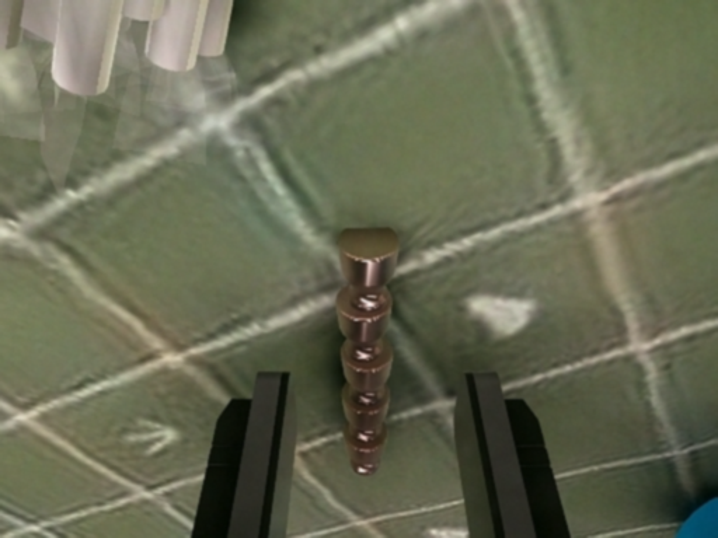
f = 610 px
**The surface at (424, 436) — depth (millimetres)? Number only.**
167

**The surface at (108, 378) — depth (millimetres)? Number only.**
151

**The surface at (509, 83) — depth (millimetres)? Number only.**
95

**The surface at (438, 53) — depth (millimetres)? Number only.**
92

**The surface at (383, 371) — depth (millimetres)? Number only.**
134

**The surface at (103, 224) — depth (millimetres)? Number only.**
117

